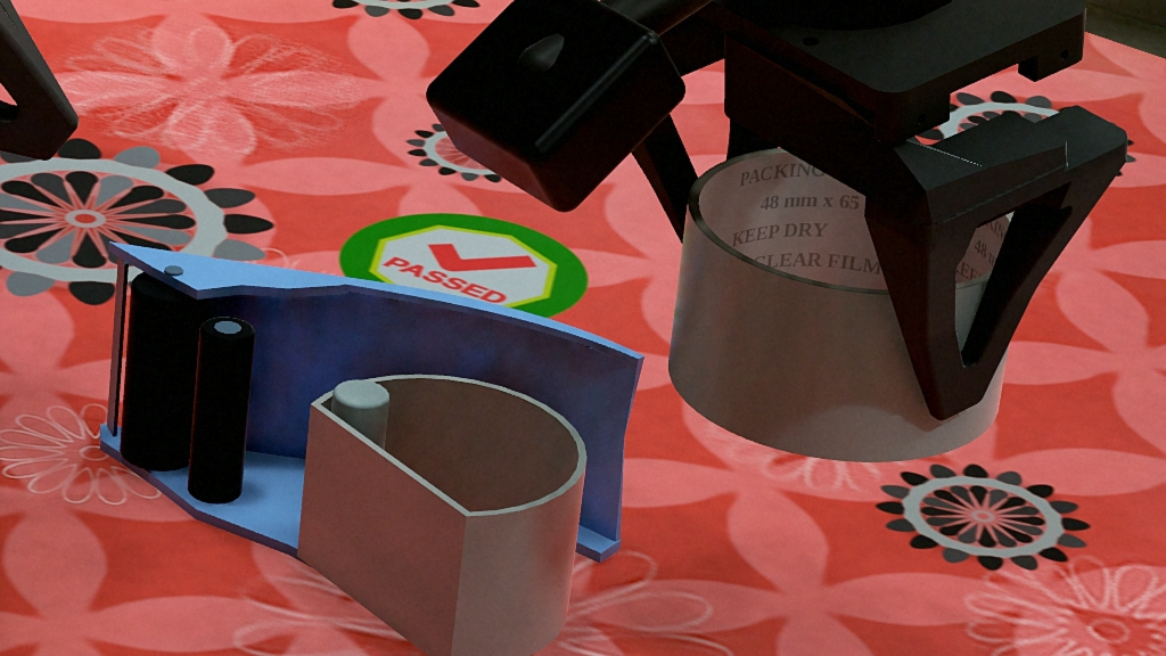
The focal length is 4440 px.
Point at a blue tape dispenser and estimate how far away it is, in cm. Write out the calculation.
Location: (393, 450)
Edges: (100, 423), (621, 501)
Apparent size = √((621 − 100)² + (501 − 423)²) = 527 px
Real size ≈ 14.3 cm
Depth = focal length × real size ÷ apparent size = 4440 × 14.3 ÷ 527 = 120.5 cm
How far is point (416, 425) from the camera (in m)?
1.16
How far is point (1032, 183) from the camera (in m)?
1.01
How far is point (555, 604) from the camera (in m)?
1.12
